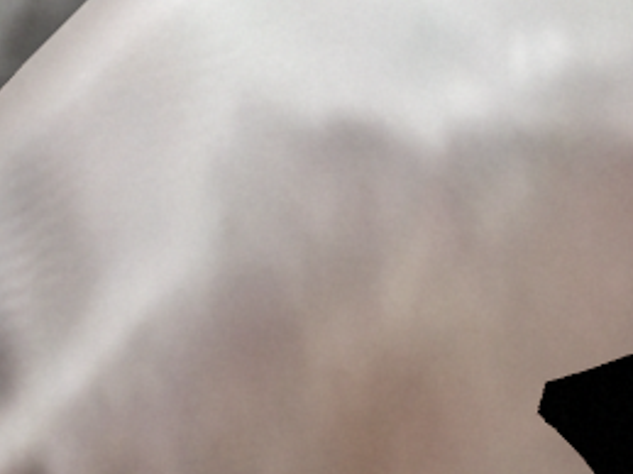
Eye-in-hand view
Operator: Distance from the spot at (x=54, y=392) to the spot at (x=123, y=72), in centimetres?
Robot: 3.1
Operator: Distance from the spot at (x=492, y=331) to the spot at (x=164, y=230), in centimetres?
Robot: 3.1
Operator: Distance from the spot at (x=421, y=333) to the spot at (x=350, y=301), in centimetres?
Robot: 0.7
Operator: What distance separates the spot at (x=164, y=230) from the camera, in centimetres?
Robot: 9.6
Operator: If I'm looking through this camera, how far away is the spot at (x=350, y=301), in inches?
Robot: 3.7
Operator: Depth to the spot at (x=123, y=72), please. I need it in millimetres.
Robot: 102
